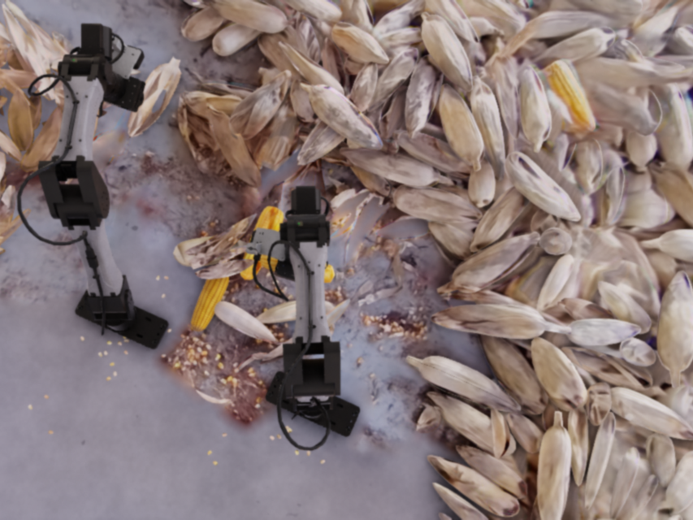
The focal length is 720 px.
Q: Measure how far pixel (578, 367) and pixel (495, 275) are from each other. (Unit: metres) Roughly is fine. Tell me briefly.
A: Estimated: 0.3 m.
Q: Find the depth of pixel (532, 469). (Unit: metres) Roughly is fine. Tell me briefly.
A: Somewhere near 1.5 m.
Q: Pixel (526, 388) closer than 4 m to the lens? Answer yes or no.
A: yes
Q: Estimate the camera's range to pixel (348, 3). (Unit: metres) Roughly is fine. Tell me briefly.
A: Its depth is about 1.8 m.
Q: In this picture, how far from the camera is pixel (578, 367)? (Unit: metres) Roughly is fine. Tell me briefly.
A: Pixel (578, 367) sits about 1.6 m away.
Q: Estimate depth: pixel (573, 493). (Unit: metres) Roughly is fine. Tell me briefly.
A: 1.5 m from the camera.
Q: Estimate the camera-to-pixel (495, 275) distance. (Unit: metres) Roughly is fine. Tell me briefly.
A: Pixel (495, 275) sits about 1.6 m away.
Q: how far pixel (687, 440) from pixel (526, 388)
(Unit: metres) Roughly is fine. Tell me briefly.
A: approx 0.4 m
